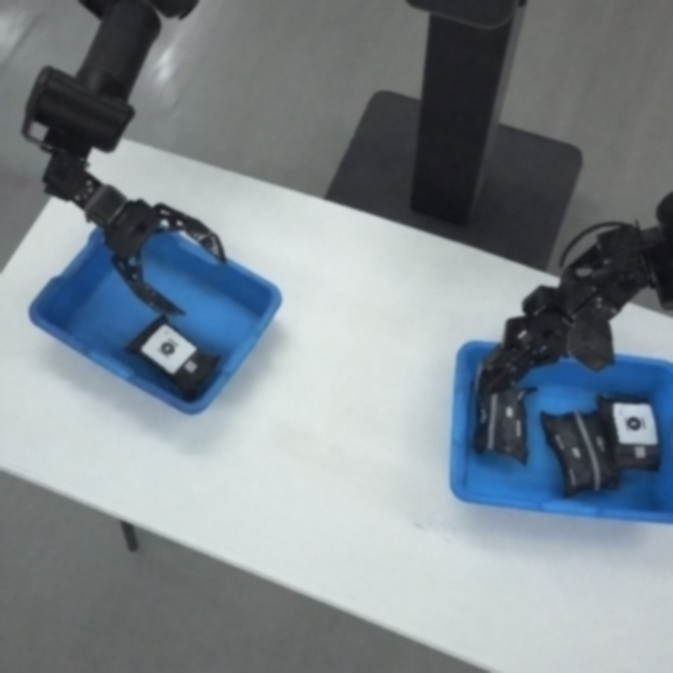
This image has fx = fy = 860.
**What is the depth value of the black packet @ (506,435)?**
That's 1.23 m.

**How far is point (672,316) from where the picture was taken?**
It's 2.20 m away.

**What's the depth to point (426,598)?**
About 1.17 m from the camera.

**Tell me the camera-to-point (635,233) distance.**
Estimated at 1.02 m.

